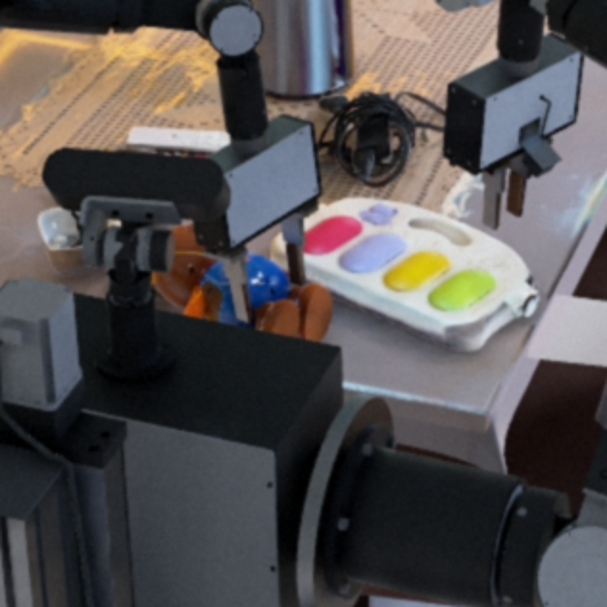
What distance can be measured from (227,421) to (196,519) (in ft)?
0.319

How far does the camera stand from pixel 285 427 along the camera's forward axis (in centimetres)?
223.6

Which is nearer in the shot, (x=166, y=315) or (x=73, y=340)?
(x=73, y=340)

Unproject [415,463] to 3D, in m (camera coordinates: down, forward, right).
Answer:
(0.139, 2.280, 0.097)

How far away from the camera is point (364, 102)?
117.09 inches

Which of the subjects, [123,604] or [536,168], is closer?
[123,604]

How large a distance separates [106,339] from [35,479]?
0.908ft

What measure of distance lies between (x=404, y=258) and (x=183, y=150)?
358 millimetres

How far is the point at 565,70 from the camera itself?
8.114 ft

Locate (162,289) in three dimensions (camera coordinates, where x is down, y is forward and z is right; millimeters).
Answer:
(-15, 2723, -145)

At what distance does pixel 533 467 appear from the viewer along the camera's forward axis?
119.76 inches

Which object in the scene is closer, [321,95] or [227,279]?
[227,279]

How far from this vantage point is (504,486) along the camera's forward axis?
2.249 m

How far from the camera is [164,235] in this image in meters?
2.239

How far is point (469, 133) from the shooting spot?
243.2 cm

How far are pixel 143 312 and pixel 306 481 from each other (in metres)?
0.203

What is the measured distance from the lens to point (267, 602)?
2.303 m
